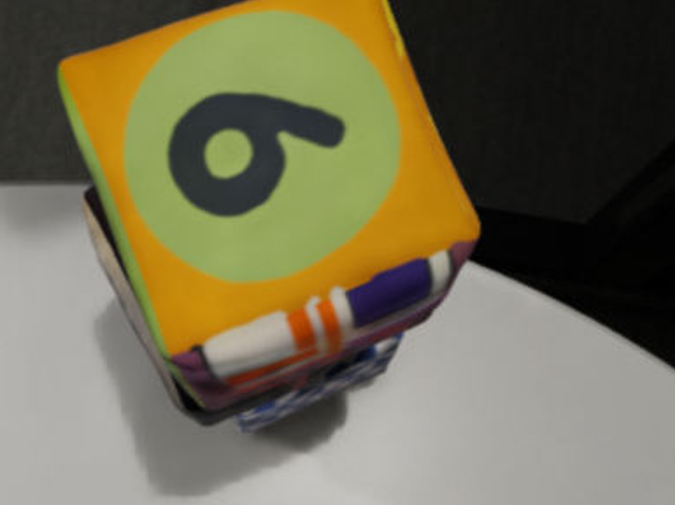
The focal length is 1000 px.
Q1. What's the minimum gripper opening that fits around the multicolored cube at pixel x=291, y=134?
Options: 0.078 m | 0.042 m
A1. 0.078 m

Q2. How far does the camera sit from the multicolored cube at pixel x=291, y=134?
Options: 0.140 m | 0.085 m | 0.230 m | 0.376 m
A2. 0.230 m

